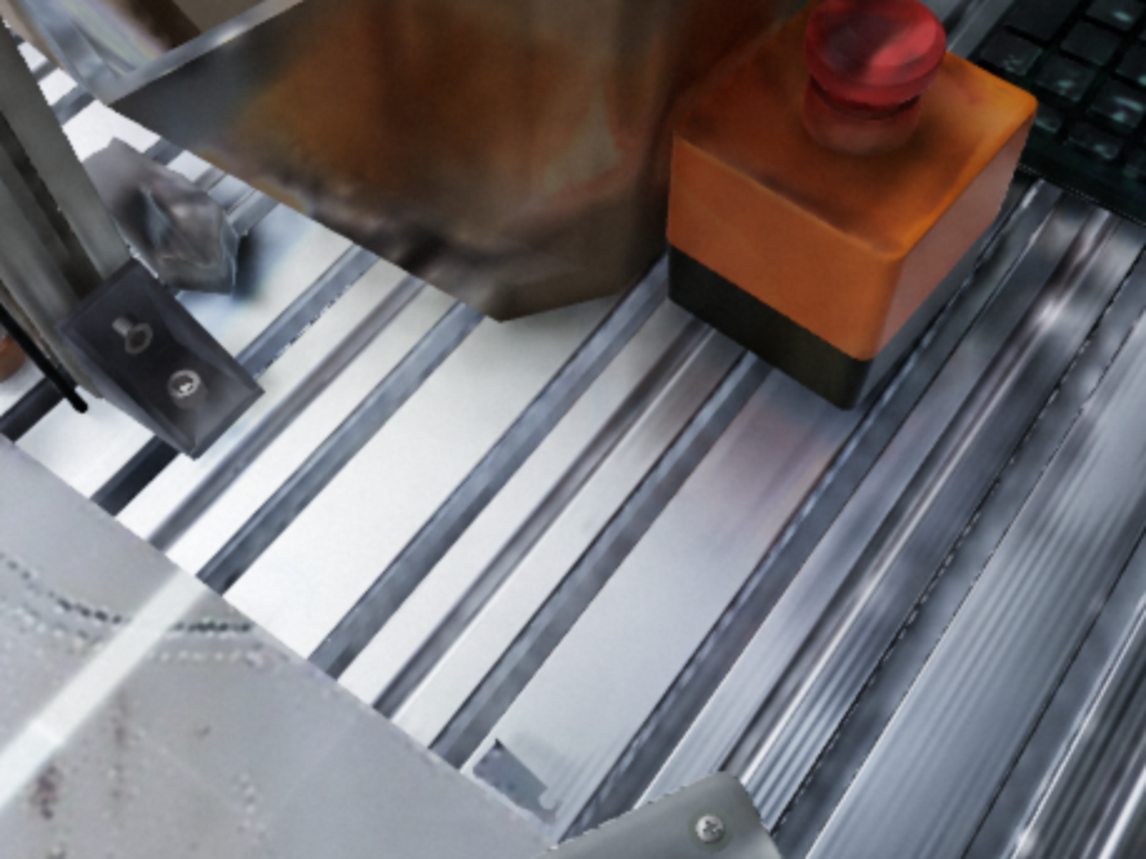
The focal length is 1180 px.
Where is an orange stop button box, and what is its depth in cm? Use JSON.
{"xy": [856, 184], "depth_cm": 28.7}
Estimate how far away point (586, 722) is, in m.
0.294
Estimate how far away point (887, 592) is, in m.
0.310
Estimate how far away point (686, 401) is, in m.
0.338
